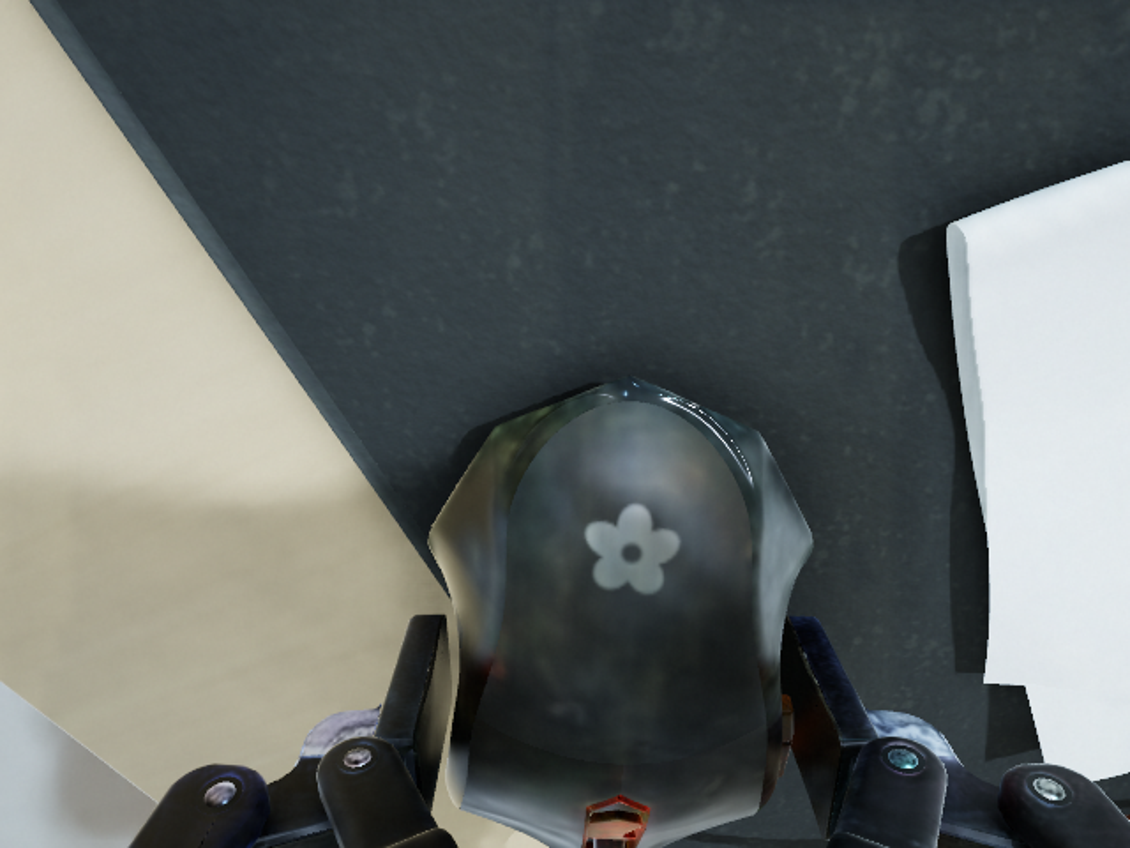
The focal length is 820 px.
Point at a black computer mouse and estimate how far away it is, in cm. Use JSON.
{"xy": [588, 624], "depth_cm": 12.5}
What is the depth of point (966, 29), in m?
0.121
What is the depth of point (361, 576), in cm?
18.3
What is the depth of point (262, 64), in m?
0.123
